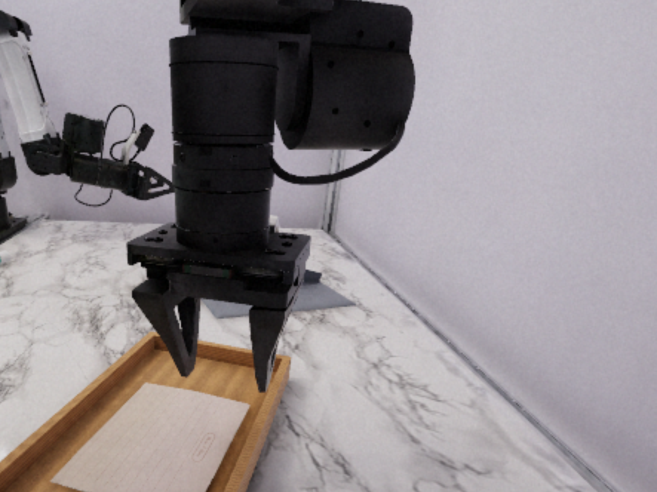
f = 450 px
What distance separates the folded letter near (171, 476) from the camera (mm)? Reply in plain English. The distance between the lens and the folded letter near (171, 476) is 277mm.
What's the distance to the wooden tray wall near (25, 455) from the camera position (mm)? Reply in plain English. From where the picture was taken, the wooden tray wall near (25, 455) is about 257mm away.
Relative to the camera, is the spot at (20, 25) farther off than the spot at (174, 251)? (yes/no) Yes.
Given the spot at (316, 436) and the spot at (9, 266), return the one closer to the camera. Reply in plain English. Out of the spot at (316, 436) and the spot at (9, 266), closest to the camera is the spot at (316, 436).
